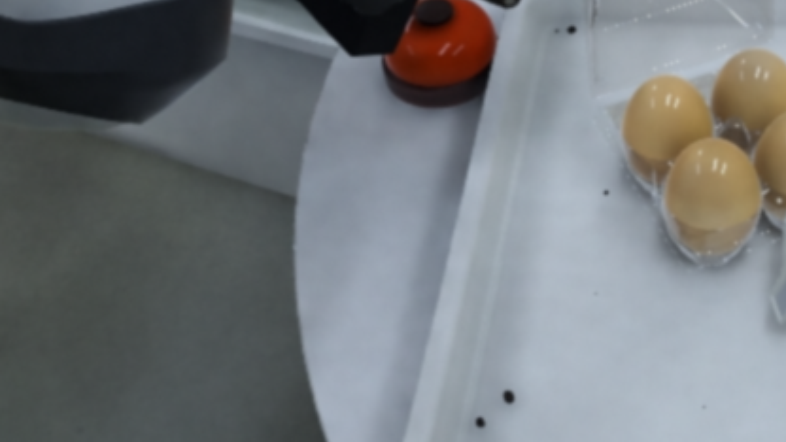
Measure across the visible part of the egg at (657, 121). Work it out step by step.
Real size ≈ 4.2 cm
Endpoints: (627, 141), (700, 95)
Size in the image = √((700 − 627)² + (141 − 95)²) = 86 px
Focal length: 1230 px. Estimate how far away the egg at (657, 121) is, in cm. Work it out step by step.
Depth = focal length × real size ÷ size in the image = 1230 × 4.2 ÷ 86 = 60.1 cm
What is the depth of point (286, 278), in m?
1.56
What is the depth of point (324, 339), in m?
0.60
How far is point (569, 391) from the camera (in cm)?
55.9
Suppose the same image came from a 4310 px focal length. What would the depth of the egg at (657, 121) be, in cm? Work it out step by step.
Depth = focal length × real size ÷ size in the image = 4310 × 4.2 ÷ 86 = 210.5 cm
